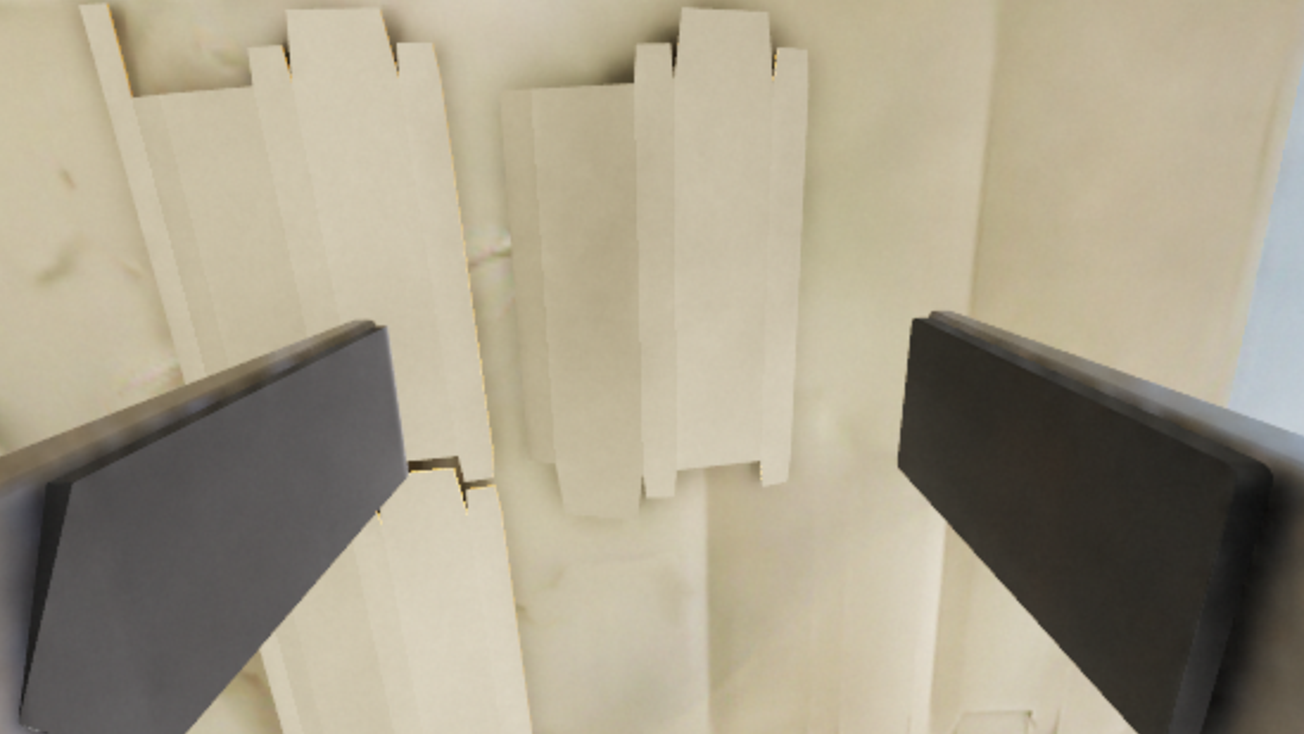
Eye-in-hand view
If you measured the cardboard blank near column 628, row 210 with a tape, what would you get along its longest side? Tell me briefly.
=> Roughly 12 cm.
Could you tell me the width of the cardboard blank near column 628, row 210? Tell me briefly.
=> roughly 8 cm
